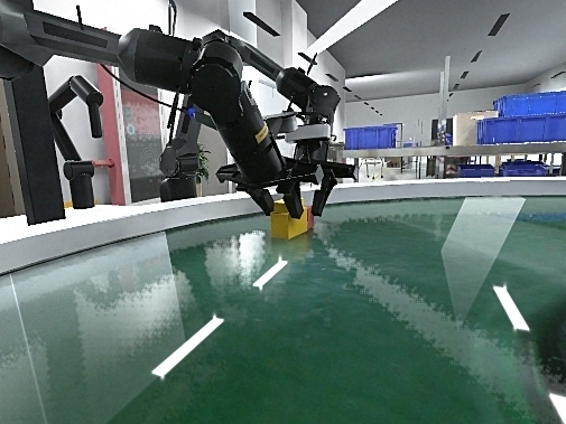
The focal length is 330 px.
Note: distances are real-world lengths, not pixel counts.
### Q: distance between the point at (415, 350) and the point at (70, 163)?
113.0 centimetres

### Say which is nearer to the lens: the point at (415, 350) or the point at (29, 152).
the point at (415, 350)

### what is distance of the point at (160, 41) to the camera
32.6 centimetres

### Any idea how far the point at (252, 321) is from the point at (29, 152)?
57.5 centimetres

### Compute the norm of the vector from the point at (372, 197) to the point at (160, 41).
62.6 centimetres

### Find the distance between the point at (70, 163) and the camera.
100.5 centimetres

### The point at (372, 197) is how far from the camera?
83.7 centimetres

